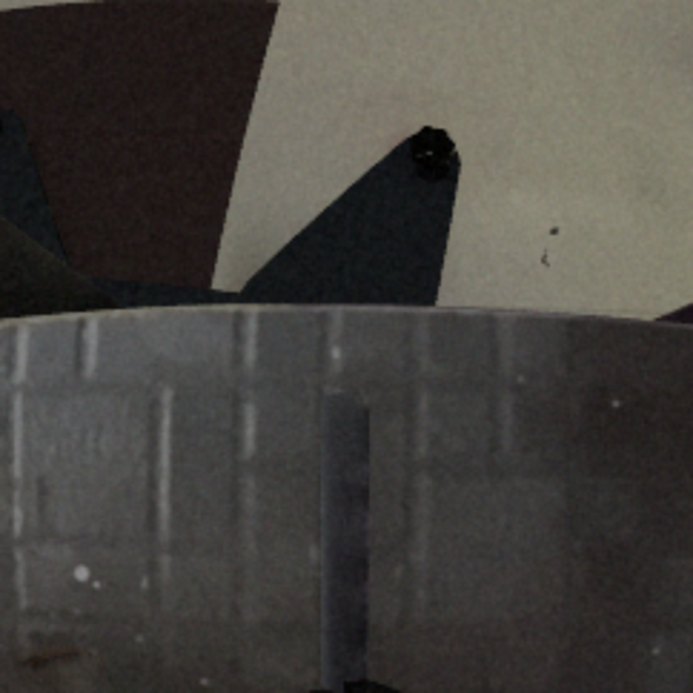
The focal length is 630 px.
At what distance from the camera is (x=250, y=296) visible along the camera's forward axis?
871 mm

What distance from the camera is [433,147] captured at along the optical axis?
85.9 centimetres

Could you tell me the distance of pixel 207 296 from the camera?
87.0cm

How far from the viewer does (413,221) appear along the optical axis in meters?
0.900
